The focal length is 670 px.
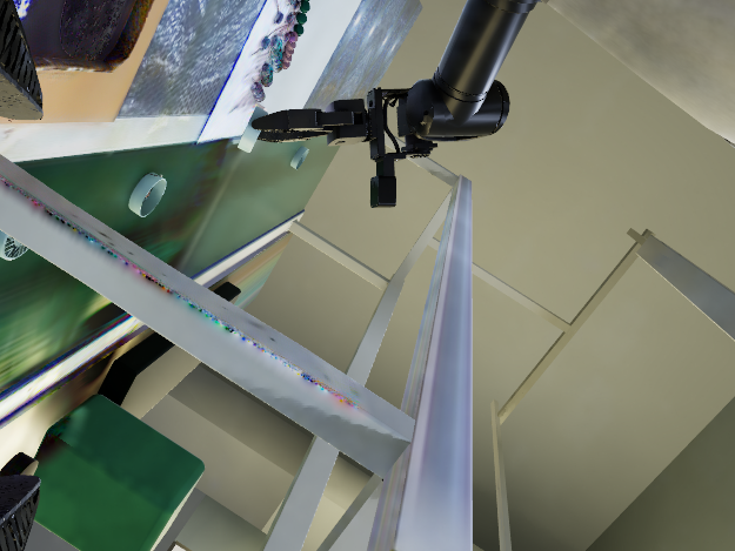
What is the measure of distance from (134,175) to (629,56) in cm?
72.2

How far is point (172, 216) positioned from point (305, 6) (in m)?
0.417

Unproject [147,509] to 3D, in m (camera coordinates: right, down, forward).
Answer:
(-0.391, 0.415, 1.143)

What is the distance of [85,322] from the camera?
106.9 centimetres

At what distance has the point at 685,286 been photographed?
5.586 feet

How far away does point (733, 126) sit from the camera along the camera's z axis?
34.6cm

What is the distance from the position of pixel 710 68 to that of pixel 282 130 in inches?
28.02

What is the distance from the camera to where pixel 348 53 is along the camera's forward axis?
5.697 feet

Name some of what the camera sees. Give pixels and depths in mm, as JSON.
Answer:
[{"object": "pale hollow cylinder", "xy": [154, 190], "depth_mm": 1004}, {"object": "green rectangular block", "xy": [113, 492], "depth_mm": 1146}]

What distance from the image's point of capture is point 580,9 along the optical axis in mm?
347

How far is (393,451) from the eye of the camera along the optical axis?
49.5 cm

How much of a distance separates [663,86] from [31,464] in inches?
42.82

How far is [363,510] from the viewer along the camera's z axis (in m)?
0.509

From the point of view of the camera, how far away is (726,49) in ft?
0.925

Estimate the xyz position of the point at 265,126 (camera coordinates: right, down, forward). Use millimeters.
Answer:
(-145, -206, 944)
